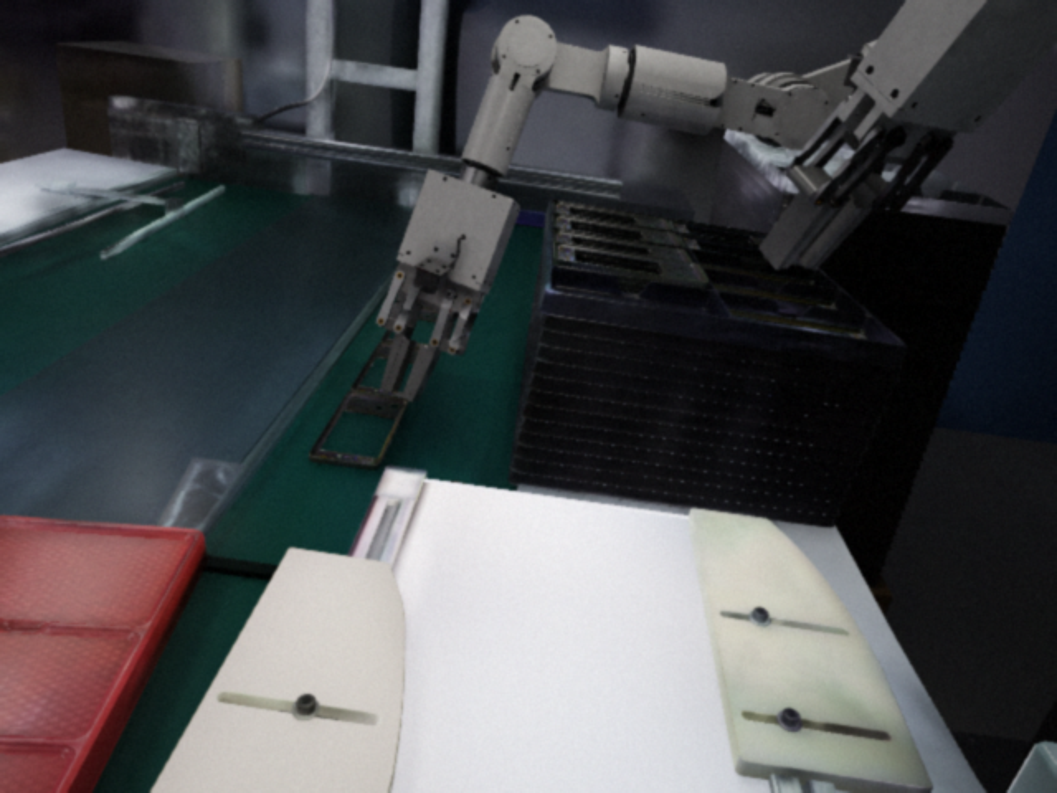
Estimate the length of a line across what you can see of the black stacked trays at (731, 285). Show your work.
Actual span ≈ 36.9 cm
Opposite edges: (541, 255), (861, 306)
Span in pixels = sqrt((861 - 541)^2 + (306 - 255)^2) = 324 px
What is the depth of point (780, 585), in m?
0.54
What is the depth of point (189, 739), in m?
0.38
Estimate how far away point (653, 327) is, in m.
0.76
